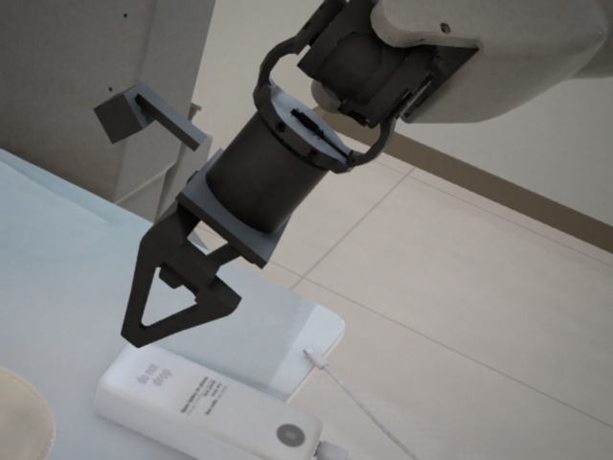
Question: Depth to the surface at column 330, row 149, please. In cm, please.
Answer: 59.9 centimeters

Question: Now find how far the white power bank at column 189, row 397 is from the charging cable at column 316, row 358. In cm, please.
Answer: 14.7 centimeters

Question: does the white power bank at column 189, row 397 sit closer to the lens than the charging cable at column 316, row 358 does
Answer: yes

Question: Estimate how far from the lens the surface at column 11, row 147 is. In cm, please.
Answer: 104.4 centimeters

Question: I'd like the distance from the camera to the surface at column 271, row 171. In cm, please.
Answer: 59.0 centimeters

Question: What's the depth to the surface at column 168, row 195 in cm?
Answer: 131.8 centimeters

